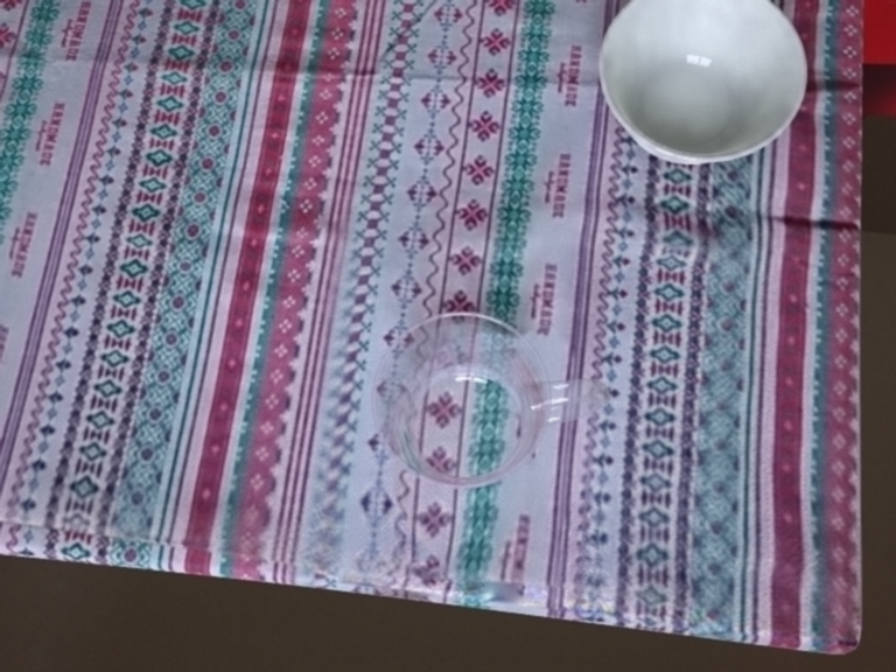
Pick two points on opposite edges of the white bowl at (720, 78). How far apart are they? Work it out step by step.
True size ≈ 10.6 cm
Edges: (601, 82), (807, 82)
Apparent size = 807 − 601 = 206 px
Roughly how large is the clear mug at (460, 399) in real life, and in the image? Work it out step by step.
True size ≈ 7.9 cm
Edges: (389, 452), (533, 347)
Apparent size = √((533 − 389)² + (452 − 347)²) = 178 px
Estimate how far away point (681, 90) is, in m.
0.513
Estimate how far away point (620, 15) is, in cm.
47.3
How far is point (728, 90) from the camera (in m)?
0.508
